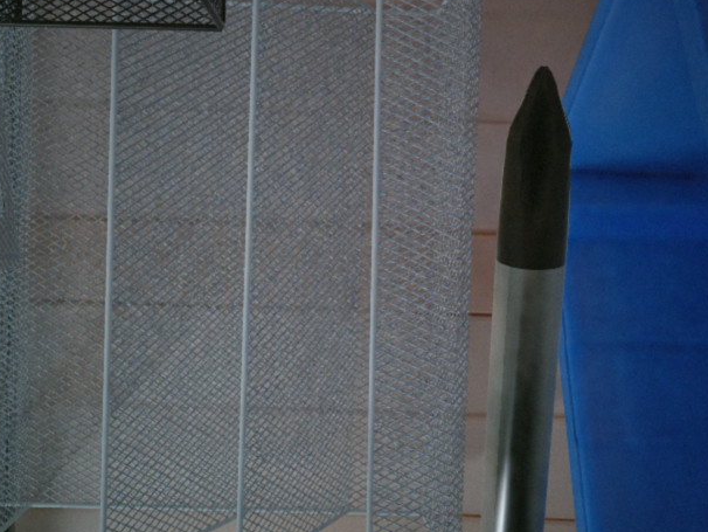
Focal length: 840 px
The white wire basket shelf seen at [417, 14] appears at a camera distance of 52.0 centimetres.
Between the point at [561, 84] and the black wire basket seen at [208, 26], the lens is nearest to the black wire basket seen at [208, 26].
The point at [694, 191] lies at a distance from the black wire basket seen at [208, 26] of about 22.5 centimetres.
